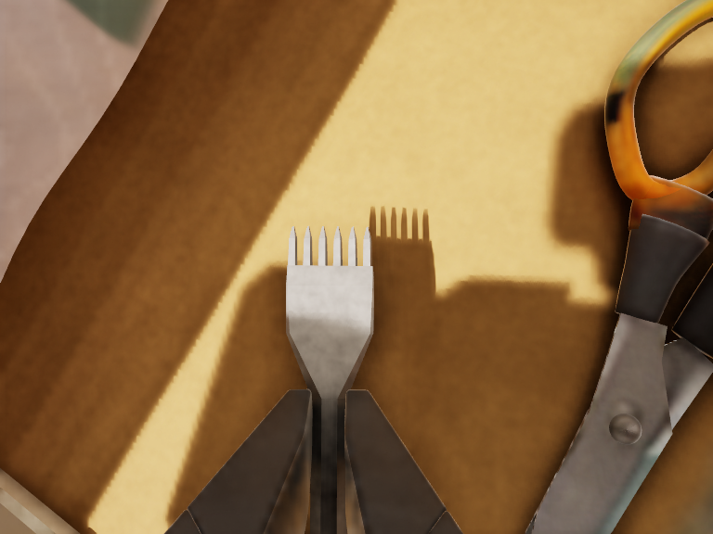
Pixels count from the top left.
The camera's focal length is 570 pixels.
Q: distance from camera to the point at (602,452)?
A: 11.4 cm
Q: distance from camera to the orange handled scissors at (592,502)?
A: 11.3 cm
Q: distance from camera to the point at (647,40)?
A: 12.1 cm
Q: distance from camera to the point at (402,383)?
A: 13.0 cm
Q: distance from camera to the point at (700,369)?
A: 11.3 cm
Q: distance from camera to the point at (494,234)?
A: 13.1 cm
